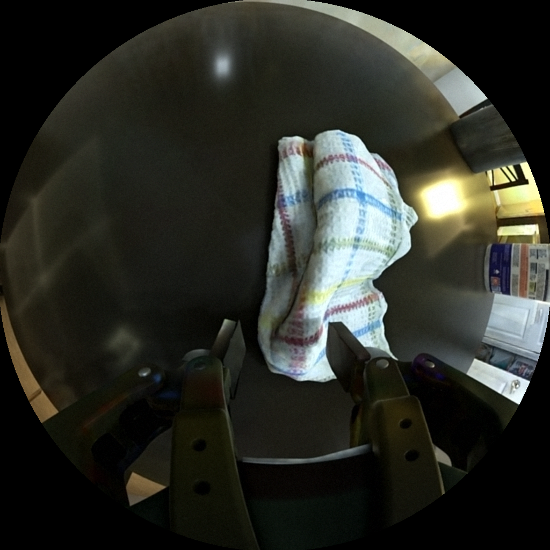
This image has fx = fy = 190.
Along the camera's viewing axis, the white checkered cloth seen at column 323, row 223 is 100 mm out.
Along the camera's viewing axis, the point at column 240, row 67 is 115 mm out.
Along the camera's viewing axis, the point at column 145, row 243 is 118 mm out.
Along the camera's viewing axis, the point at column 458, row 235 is 188 mm out.
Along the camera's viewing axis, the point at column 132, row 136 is 105 mm out.
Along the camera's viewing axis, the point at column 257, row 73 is 119 mm out.
